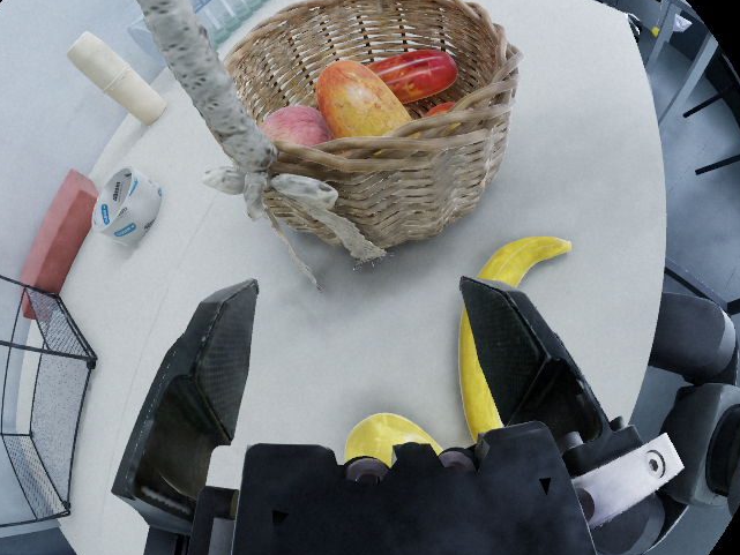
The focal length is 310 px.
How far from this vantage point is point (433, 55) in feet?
0.652

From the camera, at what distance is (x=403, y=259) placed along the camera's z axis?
0.216 meters

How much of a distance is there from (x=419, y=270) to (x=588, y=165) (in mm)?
176

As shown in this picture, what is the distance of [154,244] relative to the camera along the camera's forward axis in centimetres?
27.7

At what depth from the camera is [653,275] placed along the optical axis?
172mm

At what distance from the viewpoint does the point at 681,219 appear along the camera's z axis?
0.838 m

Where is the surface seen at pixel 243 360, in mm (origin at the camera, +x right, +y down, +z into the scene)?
(-36, 24, 81)

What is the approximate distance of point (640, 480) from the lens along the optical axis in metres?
0.028

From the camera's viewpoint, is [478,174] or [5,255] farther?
[5,255]

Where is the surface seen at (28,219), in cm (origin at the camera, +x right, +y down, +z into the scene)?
(-60.2, -11.7, 29.9)

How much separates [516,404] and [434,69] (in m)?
0.235

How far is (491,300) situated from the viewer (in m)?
0.084

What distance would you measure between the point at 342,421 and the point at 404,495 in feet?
0.613

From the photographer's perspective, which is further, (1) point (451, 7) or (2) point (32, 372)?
(2) point (32, 372)

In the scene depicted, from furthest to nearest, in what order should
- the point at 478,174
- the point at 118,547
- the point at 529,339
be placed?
the point at 118,547, the point at 478,174, the point at 529,339

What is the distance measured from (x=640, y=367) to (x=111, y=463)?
0.511 meters

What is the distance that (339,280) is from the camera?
22.1 centimetres
